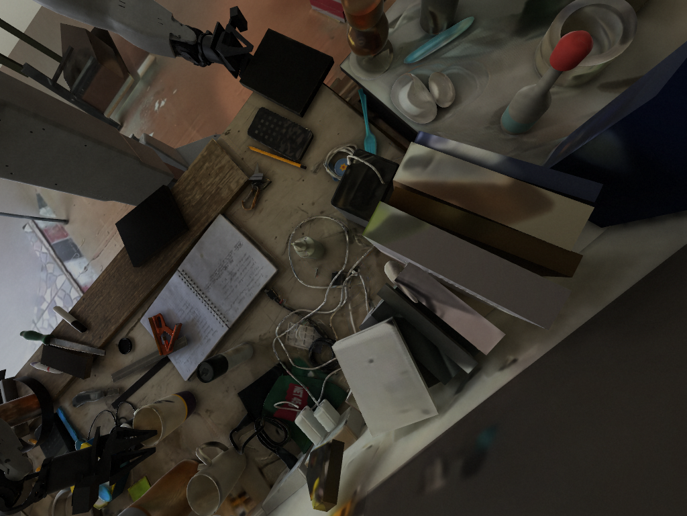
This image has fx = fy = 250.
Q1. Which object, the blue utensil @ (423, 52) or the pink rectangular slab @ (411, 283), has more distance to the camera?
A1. The blue utensil

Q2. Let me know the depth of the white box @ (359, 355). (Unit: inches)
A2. 14.4 in

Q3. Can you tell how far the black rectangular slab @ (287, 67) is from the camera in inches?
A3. 24.0 in

